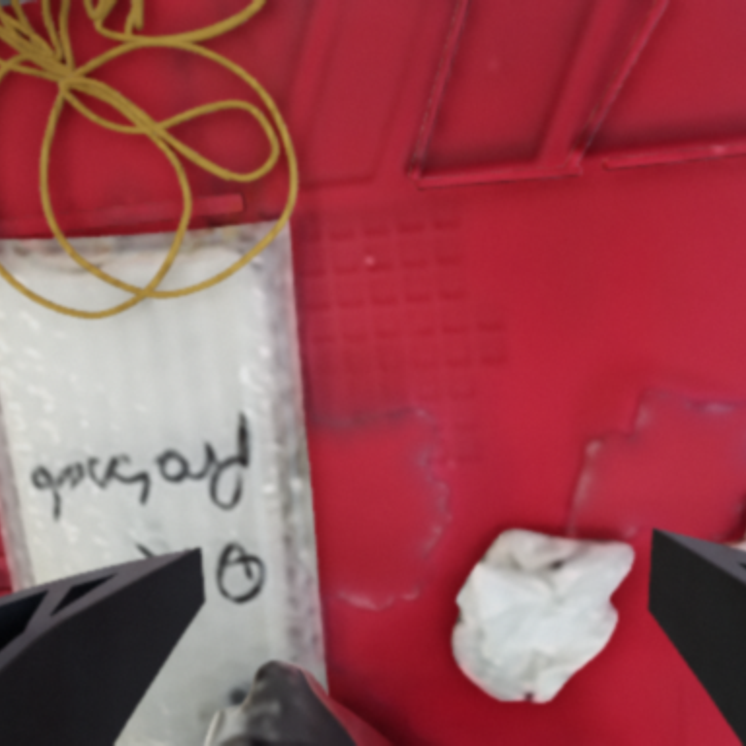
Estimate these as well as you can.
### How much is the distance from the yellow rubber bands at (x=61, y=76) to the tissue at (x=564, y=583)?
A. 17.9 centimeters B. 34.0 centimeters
A

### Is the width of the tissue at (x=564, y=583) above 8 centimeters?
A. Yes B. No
B

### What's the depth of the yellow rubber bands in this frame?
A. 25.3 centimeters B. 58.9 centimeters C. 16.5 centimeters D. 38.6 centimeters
C

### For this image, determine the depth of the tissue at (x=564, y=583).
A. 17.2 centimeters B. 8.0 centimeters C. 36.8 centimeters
A

